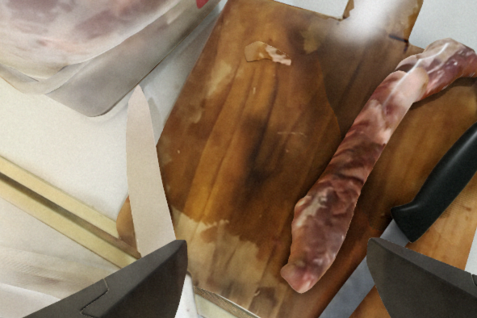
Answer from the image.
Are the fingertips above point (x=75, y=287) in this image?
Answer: yes
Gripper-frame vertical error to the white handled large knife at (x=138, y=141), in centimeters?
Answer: 1.2 up
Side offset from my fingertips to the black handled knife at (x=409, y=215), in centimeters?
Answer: 12.4 right
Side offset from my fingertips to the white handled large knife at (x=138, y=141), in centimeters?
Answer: 12.1 left
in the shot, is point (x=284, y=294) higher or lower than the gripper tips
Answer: lower
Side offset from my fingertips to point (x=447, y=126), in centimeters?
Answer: 17.6 right
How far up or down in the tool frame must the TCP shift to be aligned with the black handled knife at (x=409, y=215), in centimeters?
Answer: 4.1 down
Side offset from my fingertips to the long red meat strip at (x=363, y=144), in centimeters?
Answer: 9.0 right
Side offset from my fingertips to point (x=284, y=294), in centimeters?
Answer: 1.9 right
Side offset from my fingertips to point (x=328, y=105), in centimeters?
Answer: 6.7 right
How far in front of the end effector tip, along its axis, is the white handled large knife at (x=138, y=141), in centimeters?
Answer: 19.7
